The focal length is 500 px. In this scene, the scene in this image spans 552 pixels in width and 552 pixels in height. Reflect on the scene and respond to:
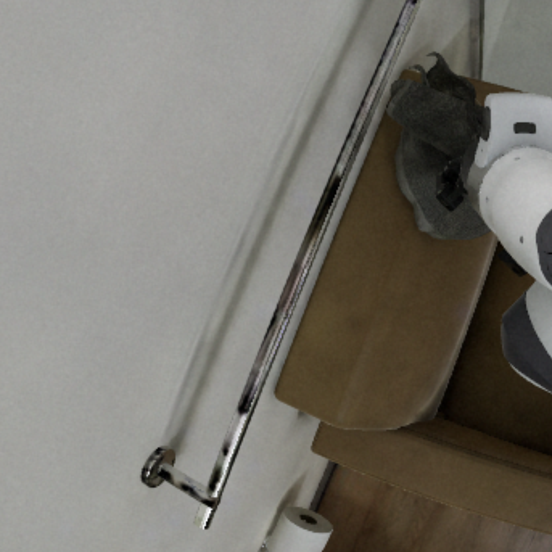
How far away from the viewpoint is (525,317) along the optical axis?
0.382m

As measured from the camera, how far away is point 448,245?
2.460ft

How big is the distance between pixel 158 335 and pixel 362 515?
1.314 m

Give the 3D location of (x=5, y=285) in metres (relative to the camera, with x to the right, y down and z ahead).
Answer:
(-0.161, 0.011, 0.272)

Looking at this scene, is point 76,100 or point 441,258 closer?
point 76,100

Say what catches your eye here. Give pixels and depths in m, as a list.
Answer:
- white toilet paper roll (303, 551): 1.008 m

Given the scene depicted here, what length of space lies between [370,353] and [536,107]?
0.427m

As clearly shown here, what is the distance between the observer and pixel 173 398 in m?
0.498

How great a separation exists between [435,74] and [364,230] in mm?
253

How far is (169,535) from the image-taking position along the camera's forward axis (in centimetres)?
59.9

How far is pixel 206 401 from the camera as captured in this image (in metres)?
0.570

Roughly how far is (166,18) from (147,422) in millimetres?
355

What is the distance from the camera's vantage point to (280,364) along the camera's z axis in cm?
75.3

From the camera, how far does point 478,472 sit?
761 millimetres

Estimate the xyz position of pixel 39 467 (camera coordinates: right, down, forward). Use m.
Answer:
(-0.185, 0.150, 0.346)

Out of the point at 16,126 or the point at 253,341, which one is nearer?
the point at 16,126

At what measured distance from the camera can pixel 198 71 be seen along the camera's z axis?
0.348 meters

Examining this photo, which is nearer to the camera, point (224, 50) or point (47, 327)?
point (47, 327)
